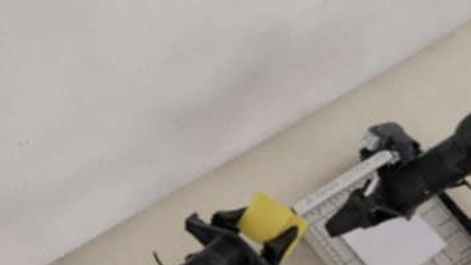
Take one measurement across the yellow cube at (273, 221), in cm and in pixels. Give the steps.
Physical size ≈ 6.0 cm
Edges: (259, 244), (283, 206)
Size in the image = √((283 − 259)² + (244 − 206)²) = 45 px
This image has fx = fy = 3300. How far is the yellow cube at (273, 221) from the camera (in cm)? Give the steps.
Distance = focal length × physical size ÷ size in the image = 3300 × 6.0 ÷ 45 = 440.0 cm
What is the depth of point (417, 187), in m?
4.326
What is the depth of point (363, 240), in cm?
452.4
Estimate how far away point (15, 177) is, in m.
4.360
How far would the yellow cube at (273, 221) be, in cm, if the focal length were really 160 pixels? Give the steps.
Distance = focal length × physical size ÷ size in the image = 160 × 6.0 ÷ 45 = 21.3 cm
